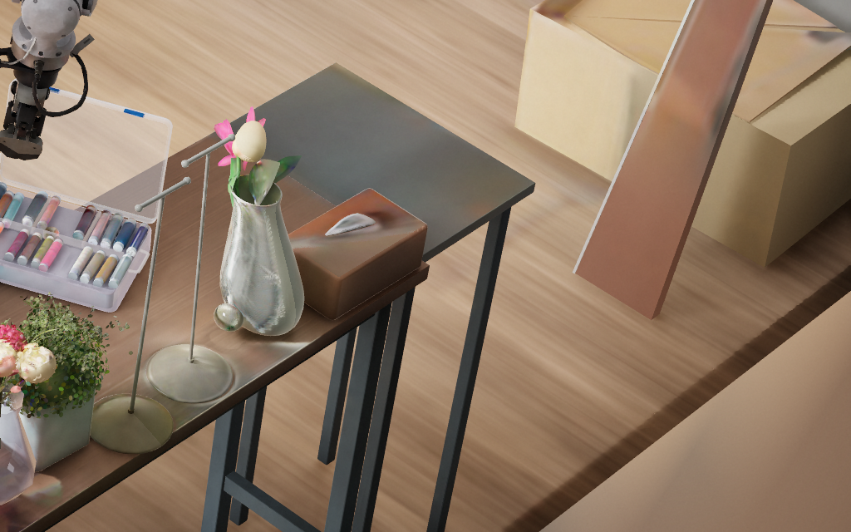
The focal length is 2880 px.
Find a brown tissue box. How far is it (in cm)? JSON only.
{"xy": [341, 241], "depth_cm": 391.9}
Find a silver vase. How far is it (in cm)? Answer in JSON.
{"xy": [253, 276], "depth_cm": 377.8}
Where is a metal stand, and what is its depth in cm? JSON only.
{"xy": [146, 426], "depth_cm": 366.4}
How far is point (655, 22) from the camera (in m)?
5.377
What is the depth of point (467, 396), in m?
4.453
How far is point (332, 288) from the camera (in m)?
3.869
